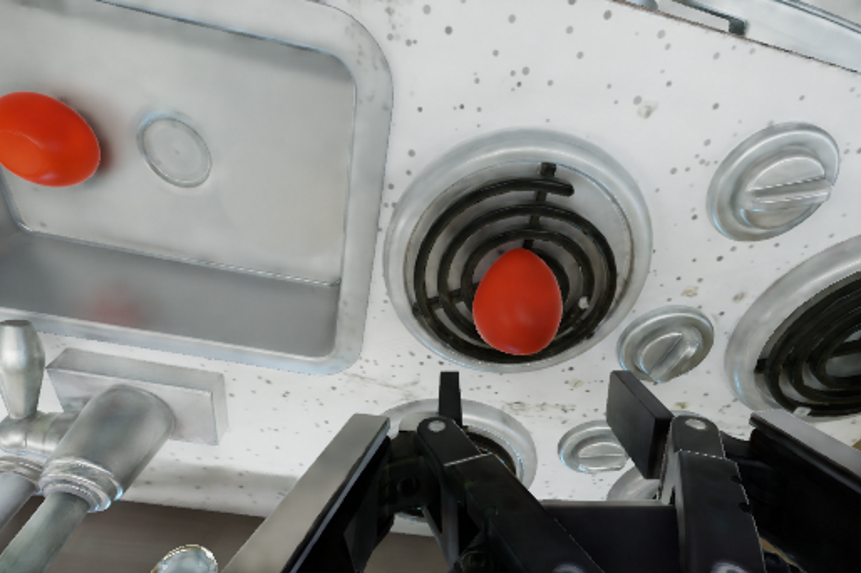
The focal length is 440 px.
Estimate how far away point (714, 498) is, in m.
0.085
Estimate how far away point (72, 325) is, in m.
0.250
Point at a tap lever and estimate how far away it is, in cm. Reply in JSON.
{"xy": [9, 351], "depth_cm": 22.3}
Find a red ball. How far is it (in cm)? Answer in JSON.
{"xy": [47, 156], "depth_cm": 22.7}
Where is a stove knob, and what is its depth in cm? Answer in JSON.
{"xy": [791, 175], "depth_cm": 18.9}
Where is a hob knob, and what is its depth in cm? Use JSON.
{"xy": [674, 356], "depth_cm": 24.3}
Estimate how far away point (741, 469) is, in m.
0.115
